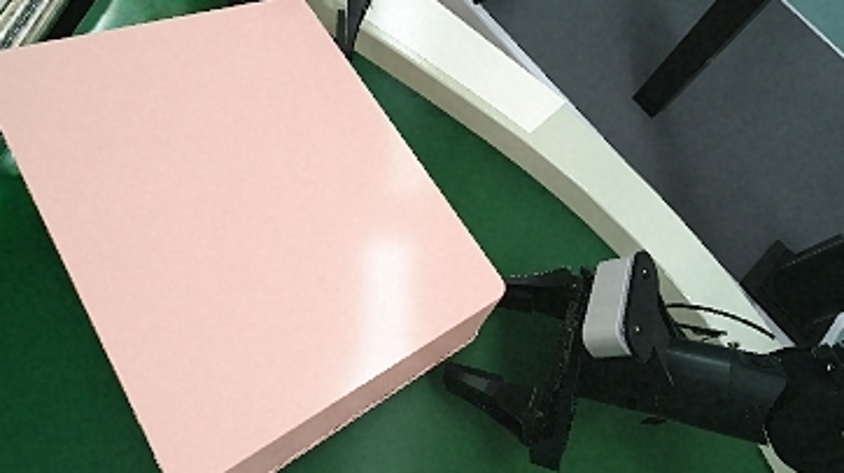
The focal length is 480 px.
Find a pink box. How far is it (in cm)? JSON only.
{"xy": [250, 262], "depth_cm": 28.2}
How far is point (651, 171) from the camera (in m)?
0.619
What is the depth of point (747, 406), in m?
0.290
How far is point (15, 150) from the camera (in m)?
0.272
